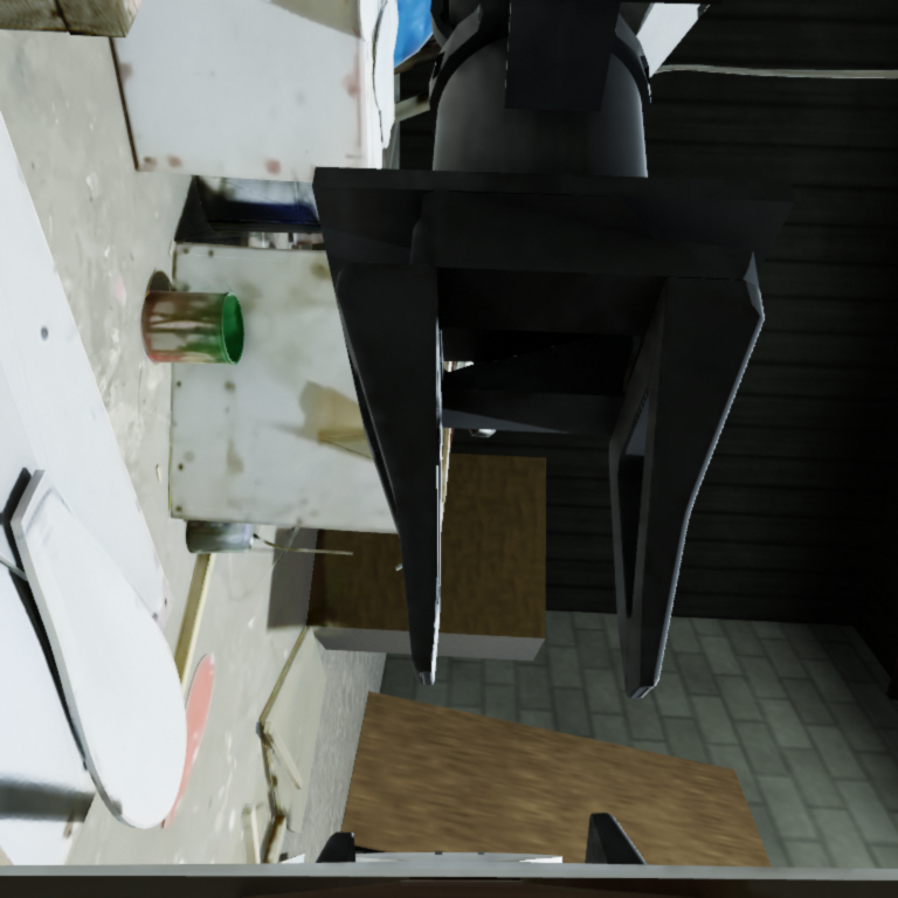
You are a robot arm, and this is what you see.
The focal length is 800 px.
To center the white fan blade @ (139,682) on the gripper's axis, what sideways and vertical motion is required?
left 12.5 cm and down 10.8 cm
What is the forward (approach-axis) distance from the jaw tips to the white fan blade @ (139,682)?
15.9 cm
